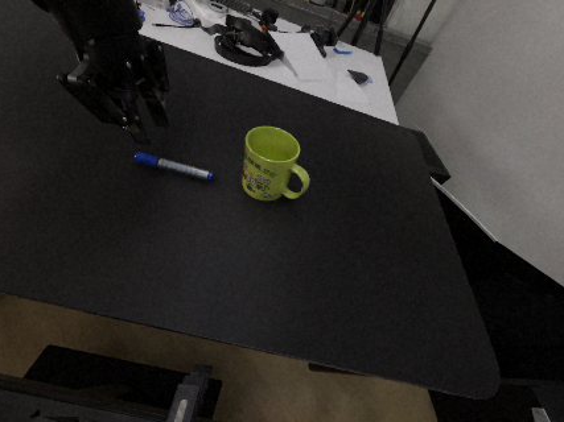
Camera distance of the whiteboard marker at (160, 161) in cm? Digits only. 35.8
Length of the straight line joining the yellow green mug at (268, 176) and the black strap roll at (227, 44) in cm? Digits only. 68.1
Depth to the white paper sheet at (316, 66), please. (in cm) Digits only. 83.6
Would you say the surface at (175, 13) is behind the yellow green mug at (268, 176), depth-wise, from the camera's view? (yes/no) Yes
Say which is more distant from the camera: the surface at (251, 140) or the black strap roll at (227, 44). black strap roll at (227, 44)
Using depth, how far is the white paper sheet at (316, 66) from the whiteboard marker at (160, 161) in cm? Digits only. 77.2
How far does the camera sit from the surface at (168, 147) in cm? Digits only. 40.5
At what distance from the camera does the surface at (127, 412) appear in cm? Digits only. 17.8
